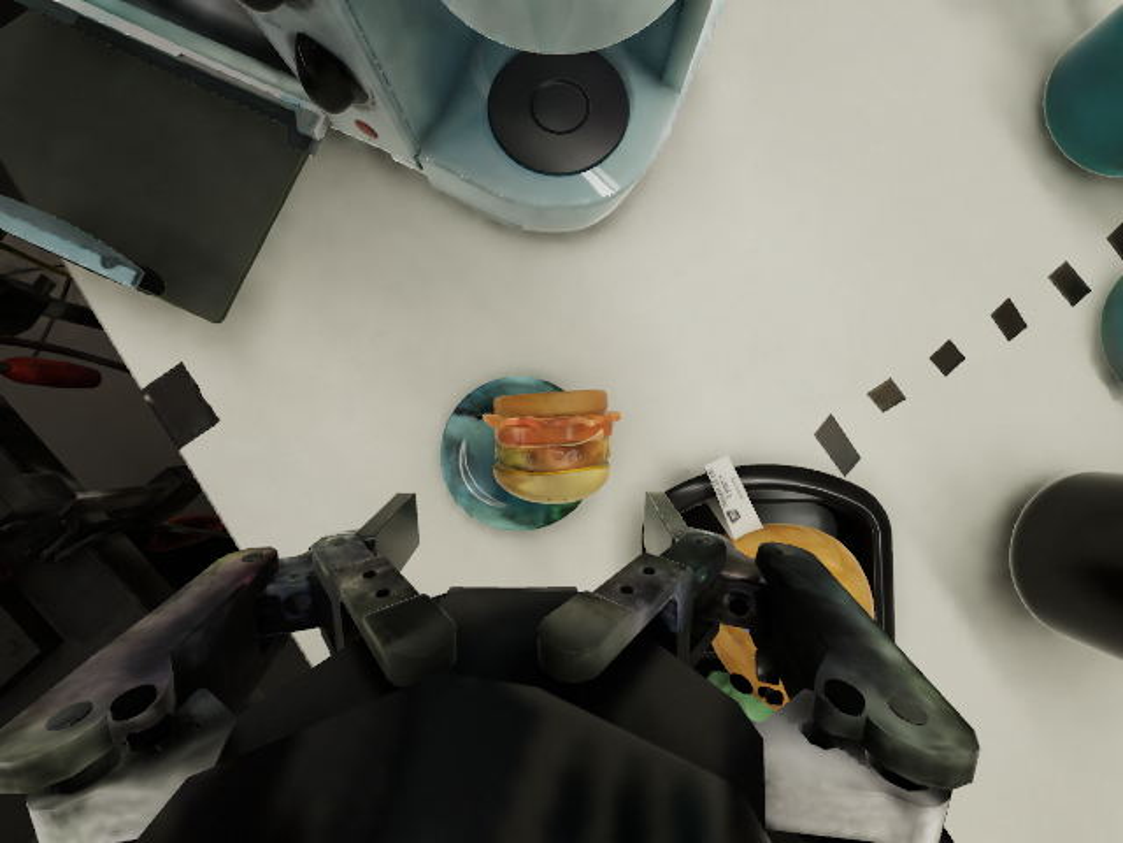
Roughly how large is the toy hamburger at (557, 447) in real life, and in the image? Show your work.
True size ≈ 6.4 cm
Endpoints: (494, 451), (610, 444)
Apparent size = √((610 - 494)² + (451 - 444)²) = 116 px
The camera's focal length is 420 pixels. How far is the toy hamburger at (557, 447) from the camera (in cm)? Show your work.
Distance = focal length × true size / apparent size = 420 × 6.4 / 116 = 23.2 cm
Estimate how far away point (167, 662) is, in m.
0.07
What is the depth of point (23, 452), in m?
0.28
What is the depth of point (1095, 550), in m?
0.23
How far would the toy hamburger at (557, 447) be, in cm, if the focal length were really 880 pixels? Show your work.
Distance = focal length × true size / apparent size = 880 × 6.4 / 116 = 48.6 cm
